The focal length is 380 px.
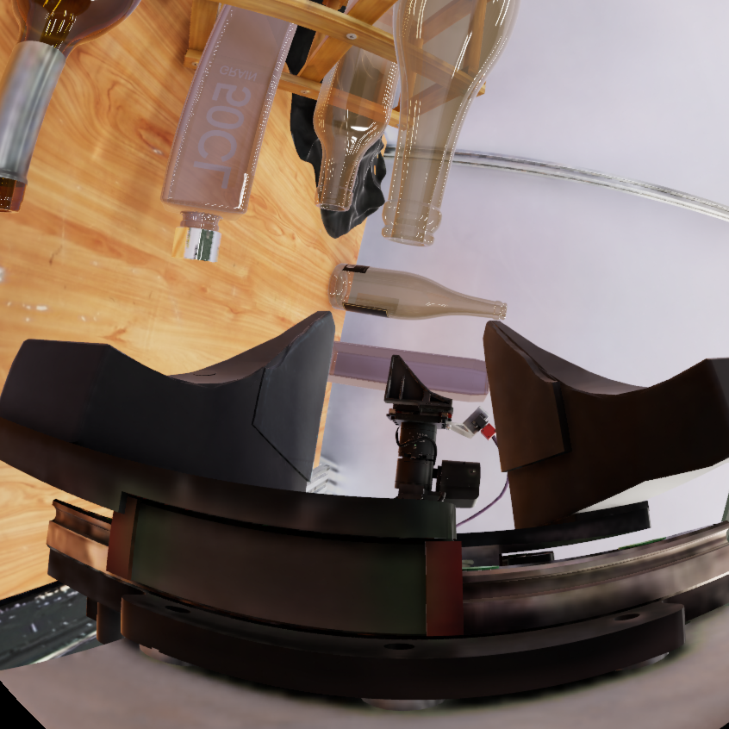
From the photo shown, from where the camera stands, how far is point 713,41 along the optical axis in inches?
8.43

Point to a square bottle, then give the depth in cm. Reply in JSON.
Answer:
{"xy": [232, 112], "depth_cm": 20.0}

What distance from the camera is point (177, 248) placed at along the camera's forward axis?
228 mm

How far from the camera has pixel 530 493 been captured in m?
0.098

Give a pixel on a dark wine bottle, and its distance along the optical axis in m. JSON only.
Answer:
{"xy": [15, 191], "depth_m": 0.098}

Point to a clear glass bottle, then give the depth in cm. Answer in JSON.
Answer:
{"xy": [363, 87], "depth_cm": 23.7}

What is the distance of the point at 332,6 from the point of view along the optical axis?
9.82 inches

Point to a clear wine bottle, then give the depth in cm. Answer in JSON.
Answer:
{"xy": [451, 38], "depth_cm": 14.4}

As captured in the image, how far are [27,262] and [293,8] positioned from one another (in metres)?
0.229

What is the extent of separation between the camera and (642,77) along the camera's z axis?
35.3 centimetres

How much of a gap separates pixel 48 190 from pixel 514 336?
28.3 cm

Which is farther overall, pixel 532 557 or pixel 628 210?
pixel 628 210

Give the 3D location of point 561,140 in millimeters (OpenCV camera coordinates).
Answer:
(386, -450, 599)

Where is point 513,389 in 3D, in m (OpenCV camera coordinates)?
(0.044, 0.008, 0.108)

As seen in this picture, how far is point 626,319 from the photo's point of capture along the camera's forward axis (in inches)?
25.92

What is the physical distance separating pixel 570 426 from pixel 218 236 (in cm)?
24.3

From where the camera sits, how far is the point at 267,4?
0.154 meters

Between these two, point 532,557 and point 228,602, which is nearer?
point 228,602

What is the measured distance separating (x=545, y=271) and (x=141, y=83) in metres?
0.754

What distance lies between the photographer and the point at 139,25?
0.172m

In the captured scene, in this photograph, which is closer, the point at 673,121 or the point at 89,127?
the point at 89,127
